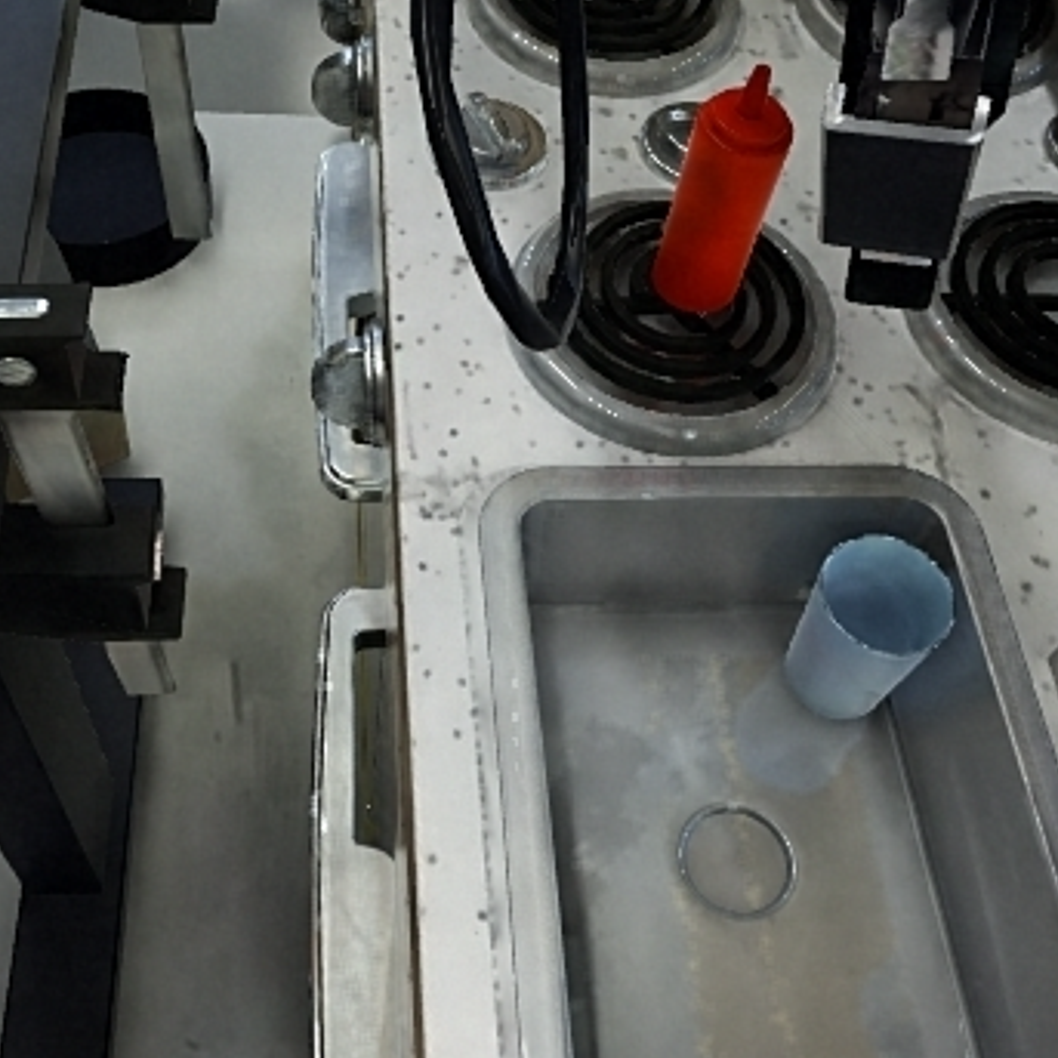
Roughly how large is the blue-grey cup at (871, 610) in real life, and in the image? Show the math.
Physical size ≈ 7.4 cm
Endpoints: (792, 690), (927, 555)
Apparent size = √((927 - 792)² + (690 - 555)²) = 191 px
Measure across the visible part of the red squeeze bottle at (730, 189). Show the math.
Physical size ≈ 3.4 cm
Endpoints: (679, 172), (770, 203)
Apparent size = √((770 - 679)² + (203 - 172)²) = 96 px
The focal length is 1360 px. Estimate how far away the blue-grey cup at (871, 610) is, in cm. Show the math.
Distance = focal length × physical size / apparent size = 1360 × 7.4 / 191 = 52.7 cm
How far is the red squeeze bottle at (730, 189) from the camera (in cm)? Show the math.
Distance = focal length × physical size / apparent size = 1360 × 3.4 / 96 = 48.2 cm
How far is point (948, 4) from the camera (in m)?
0.282
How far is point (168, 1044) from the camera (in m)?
0.903
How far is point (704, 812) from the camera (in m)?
0.502
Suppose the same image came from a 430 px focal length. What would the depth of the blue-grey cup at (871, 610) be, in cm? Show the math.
Distance = focal length × physical size / apparent size = 430 × 7.4 / 191 = 16.7 cm
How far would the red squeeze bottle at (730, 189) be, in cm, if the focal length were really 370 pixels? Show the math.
Distance = focal length × physical size / apparent size = 370 × 3.4 / 96 = 13.1 cm
